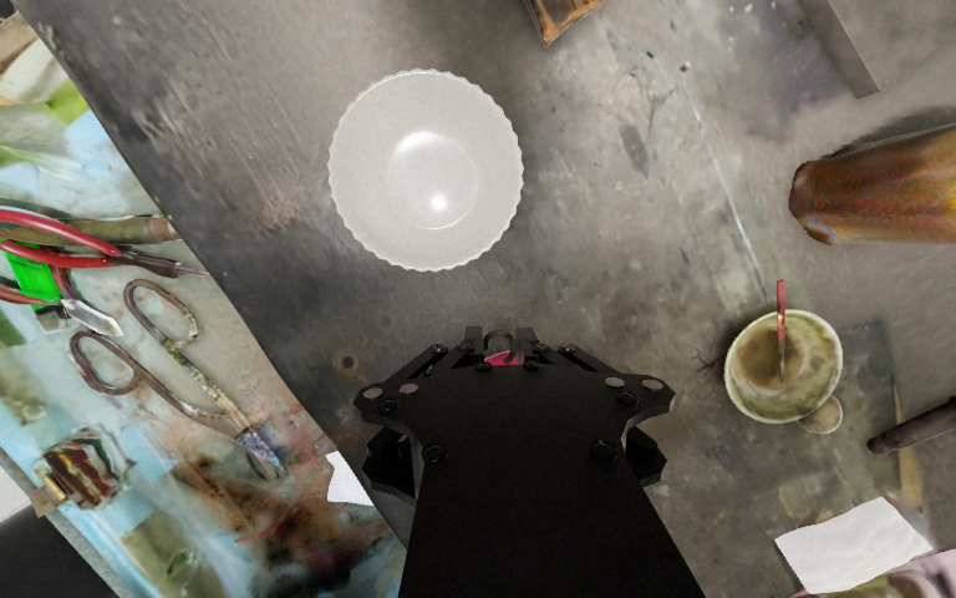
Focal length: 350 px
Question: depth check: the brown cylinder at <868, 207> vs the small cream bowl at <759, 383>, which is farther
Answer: small cream bowl

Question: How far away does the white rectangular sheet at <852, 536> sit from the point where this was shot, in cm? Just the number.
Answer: 24.3

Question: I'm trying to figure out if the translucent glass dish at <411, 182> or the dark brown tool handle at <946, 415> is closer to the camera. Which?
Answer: translucent glass dish

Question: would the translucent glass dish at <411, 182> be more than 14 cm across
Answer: No.

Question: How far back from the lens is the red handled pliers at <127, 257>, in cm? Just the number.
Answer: 27.0

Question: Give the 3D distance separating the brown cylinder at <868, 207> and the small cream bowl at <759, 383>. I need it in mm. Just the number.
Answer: 110

